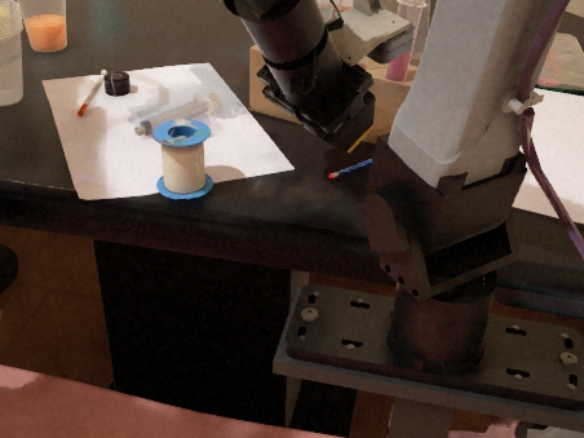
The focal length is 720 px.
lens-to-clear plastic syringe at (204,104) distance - 32 in
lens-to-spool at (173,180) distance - 26 in
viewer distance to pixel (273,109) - 32 in
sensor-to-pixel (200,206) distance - 26 in
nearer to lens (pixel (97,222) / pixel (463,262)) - Pixel (463,262)
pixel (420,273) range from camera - 17 in
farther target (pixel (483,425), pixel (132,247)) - Pixel (483,425)
